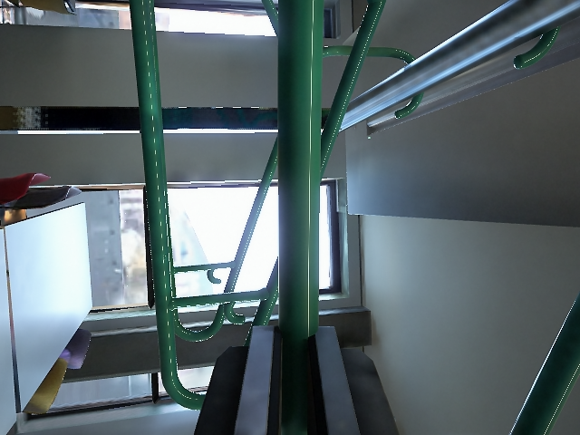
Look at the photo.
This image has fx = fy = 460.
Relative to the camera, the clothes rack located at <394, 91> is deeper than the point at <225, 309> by 148mm.
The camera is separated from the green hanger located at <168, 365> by 240mm.
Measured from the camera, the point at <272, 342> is 93mm away.
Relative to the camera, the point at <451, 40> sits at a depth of 308mm.
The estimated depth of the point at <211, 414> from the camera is 78mm.
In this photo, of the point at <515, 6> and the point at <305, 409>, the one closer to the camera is the point at <305, 409>.
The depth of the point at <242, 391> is 79mm.
